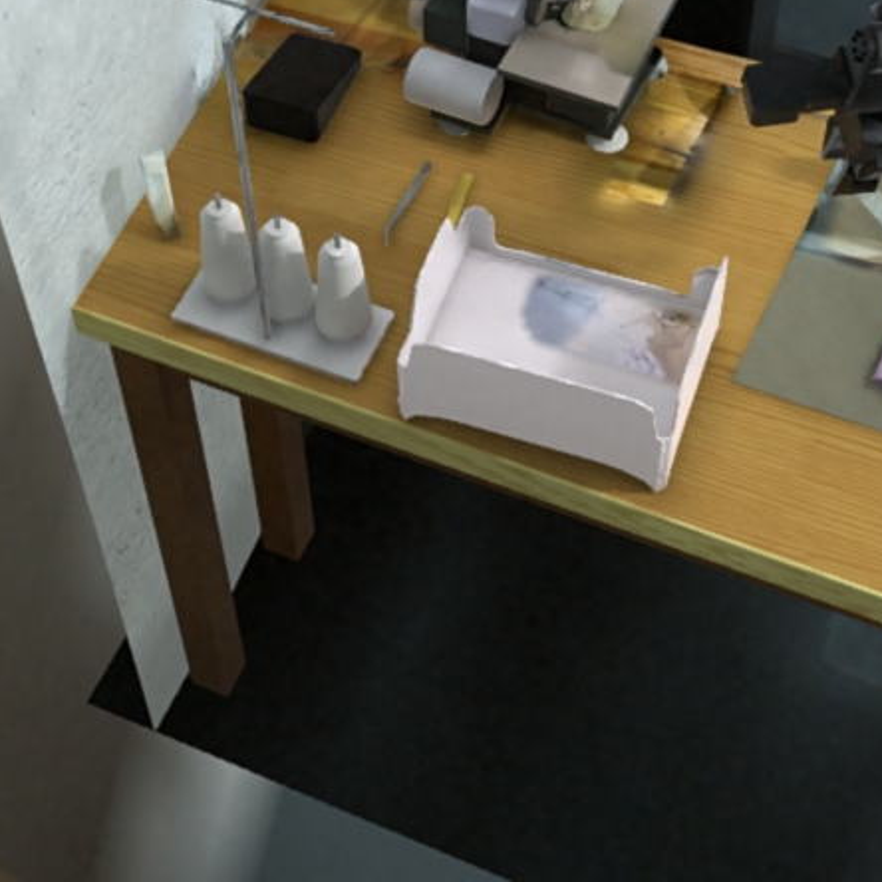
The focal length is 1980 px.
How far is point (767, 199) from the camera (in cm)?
191.9
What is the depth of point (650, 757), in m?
2.408
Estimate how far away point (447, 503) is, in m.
2.647
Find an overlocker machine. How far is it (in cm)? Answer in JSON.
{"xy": [497, 0], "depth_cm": 191.0}
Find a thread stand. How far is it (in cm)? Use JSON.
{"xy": [203, 312], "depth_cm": 184.4}
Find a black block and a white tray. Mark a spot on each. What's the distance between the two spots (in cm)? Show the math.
Black block: at (287, 108), depth ≈ 195.3 cm
White tray: at (630, 416), depth ≈ 163.9 cm
Difference in the image plane ≈ 40.9 cm
Depth difference = 195.3 - 163.9 = 31.4 cm
Total distance = √(difference in the image plane² + depth difference²) = √(40.9² + 31.4²) = 51.6 cm
